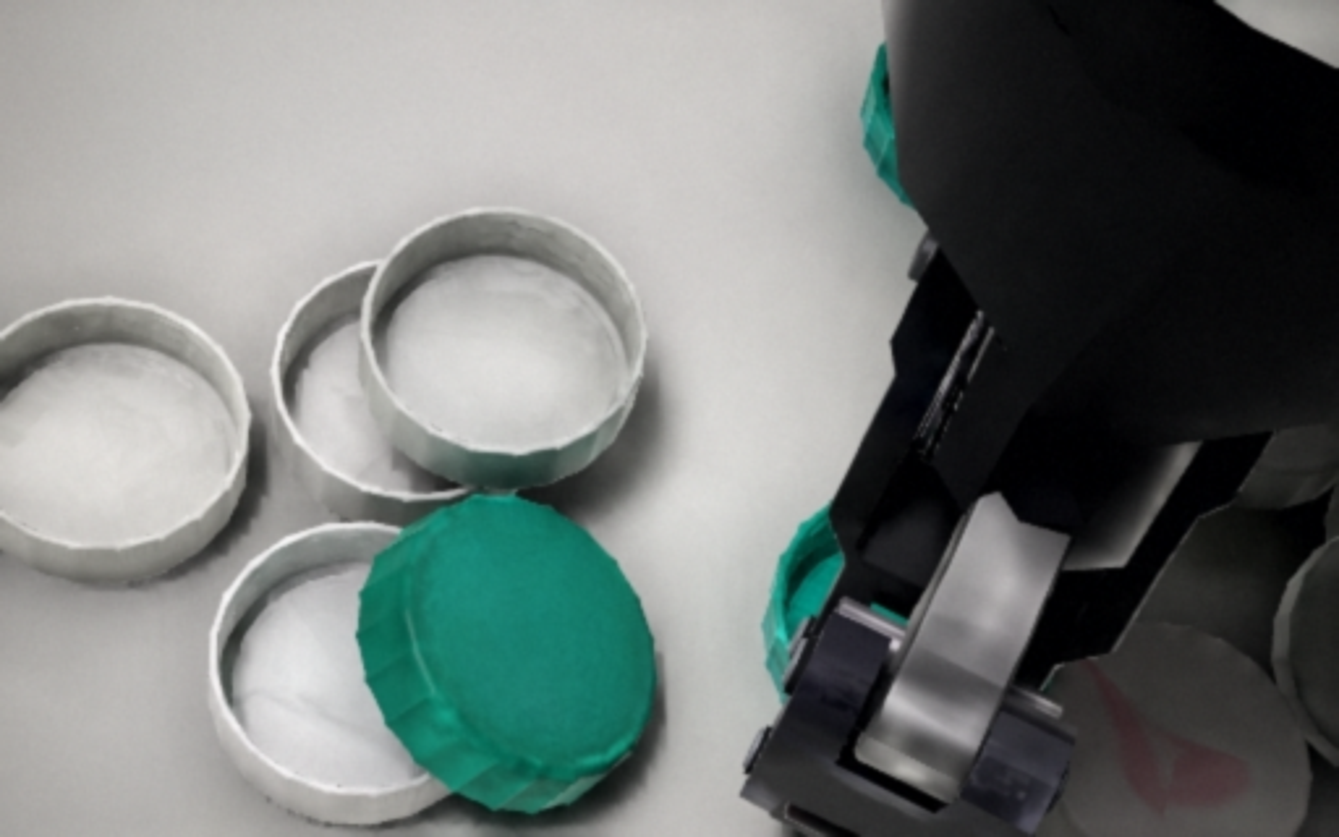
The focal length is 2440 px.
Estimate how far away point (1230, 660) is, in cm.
34.3
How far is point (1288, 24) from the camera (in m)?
0.166
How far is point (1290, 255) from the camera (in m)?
0.196
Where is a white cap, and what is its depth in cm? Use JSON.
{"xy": [500, 372], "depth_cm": 34.3}
